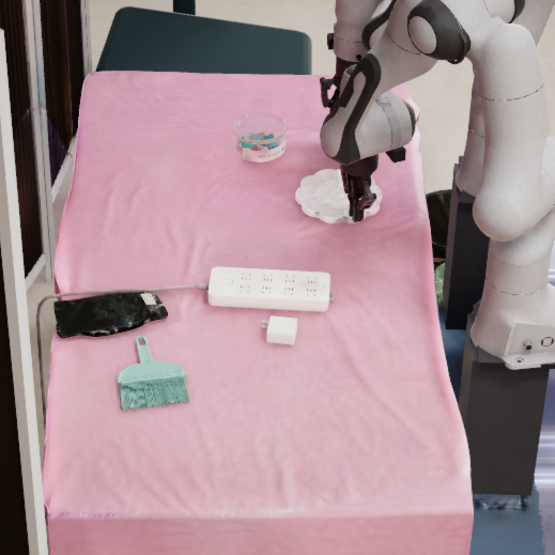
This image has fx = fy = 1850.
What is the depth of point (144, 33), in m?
4.855
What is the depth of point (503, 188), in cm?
312.4
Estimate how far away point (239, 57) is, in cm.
475.0
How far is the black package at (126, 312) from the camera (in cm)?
349.7
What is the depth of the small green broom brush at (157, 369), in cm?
338.2
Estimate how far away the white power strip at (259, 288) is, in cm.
352.8
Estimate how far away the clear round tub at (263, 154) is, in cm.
391.8
